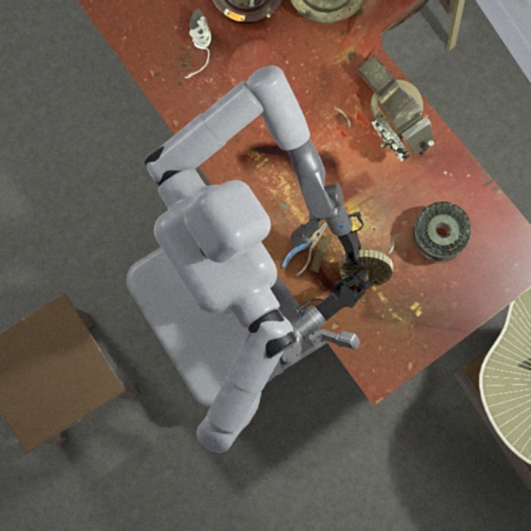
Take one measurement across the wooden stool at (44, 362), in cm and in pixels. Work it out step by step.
Actual size: about 32.2 cm
Endpoints: (19, 321), (80, 419)
Size in pixels = sqrt((80 - 19)^2 + (419 - 321)^2) = 115 px
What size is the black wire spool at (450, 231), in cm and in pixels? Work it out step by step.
Actual size: about 14.4 cm
Endpoints: (413, 231), (471, 231)
Size in pixels = 471 - 413 = 58 px
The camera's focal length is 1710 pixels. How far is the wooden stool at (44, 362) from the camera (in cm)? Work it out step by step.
Depth = focal length * actual size / size in pixels = 1710 * 32.2 / 115 = 478.8 cm
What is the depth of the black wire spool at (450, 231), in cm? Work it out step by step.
Depth = focal length * actual size / size in pixels = 1710 * 14.4 / 58 = 424.6 cm
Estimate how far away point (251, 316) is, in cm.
383.1
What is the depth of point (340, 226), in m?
4.07
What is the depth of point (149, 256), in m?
4.92
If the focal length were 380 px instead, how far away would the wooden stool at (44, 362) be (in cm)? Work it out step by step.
Depth = focal length * actual size / size in pixels = 380 * 32.2 / 115 = 106.4 cm
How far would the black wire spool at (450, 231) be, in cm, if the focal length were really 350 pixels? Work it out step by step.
Depth = focal length * actual size / size in pixels = 350 * 14.4 / 58 = 86.9 cm
